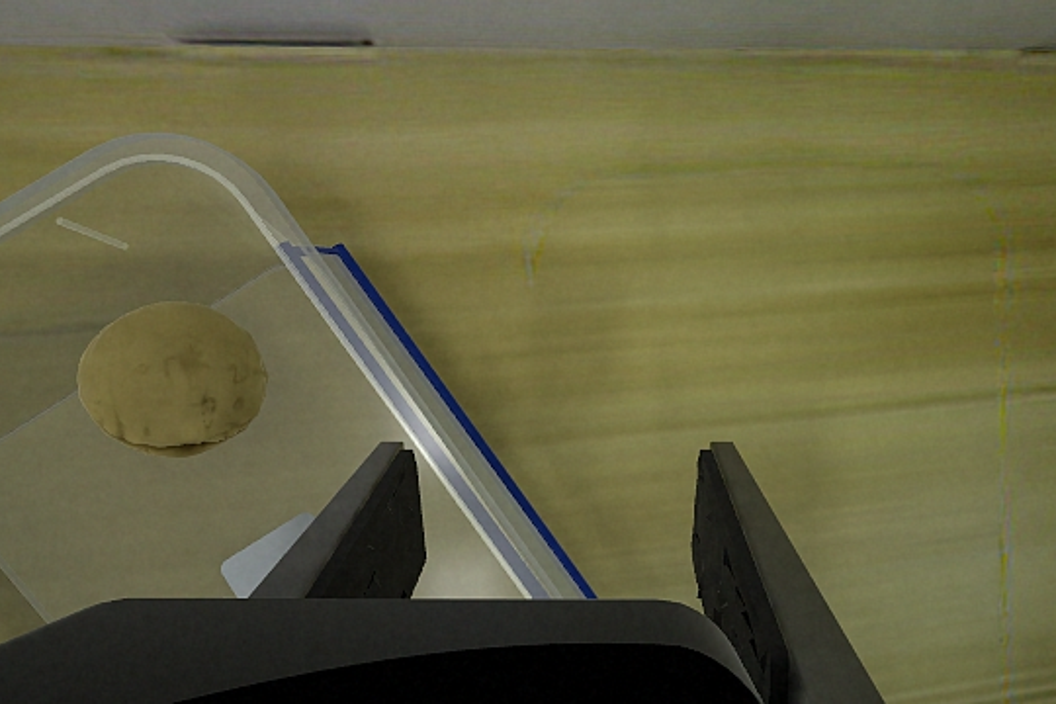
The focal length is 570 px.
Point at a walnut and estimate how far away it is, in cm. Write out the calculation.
Position in the image: (132, 374)
Edges: (137, 309), (207, 449)
Size in the image = sqrt((207 - 137)**2 + (449 - 309)**2) = 157 px
True size ~ 3.8 cm
Depth = focal length * true size / size in the image = 570 * 3.8 / 157 = 13.8 cm
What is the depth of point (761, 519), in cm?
7.9
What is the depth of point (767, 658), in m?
0.060
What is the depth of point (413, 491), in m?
0.099
